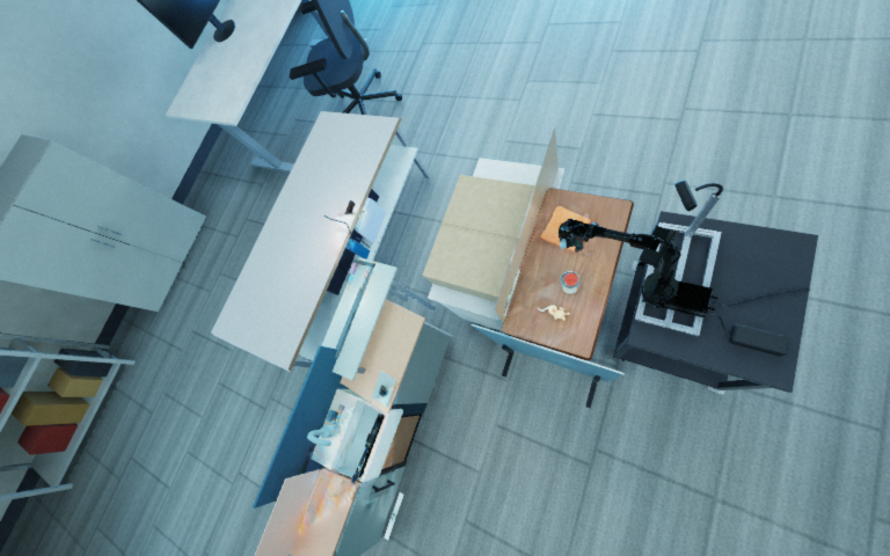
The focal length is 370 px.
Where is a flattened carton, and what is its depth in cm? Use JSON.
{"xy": [505, 294], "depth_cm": 136.0}
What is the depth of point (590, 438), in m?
1.826
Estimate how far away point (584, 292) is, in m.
1.364
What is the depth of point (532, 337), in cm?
137.7
